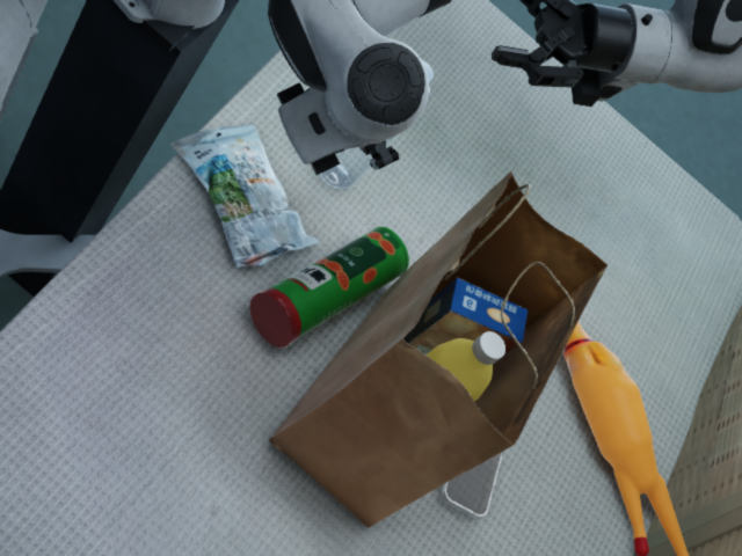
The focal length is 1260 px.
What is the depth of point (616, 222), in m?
1.839
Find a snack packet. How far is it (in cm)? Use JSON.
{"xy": [256, 198], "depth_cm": 152.2}
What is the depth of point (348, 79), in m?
1.084
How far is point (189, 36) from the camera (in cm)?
162.9
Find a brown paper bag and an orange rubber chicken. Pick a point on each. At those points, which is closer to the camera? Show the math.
Brown paper bag: pixel (364, 450), depth ≈ 132.8 cm
Orange rubber chicken: pixel (597, 399), depth ≈ 159.4 cm
Comparison: 132.8 < 159.4
Answer: brown paper bag
